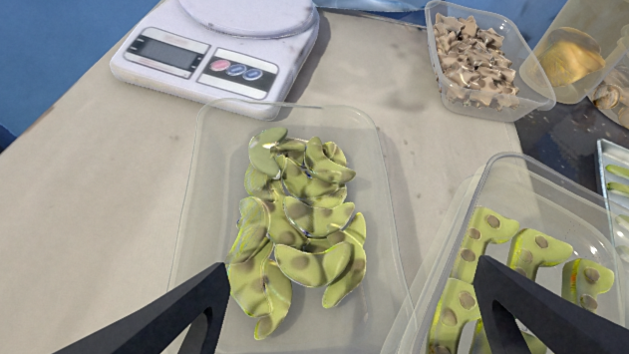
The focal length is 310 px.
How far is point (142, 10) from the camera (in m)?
0.476
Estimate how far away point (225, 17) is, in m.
0.318
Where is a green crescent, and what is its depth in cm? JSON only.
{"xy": [300, 219], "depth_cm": 21.1}
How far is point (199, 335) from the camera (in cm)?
9.6
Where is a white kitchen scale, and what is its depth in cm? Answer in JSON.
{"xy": [211, 52], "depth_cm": 29.9}
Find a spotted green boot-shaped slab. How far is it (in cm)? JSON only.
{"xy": [529, 259], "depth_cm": 20.4}
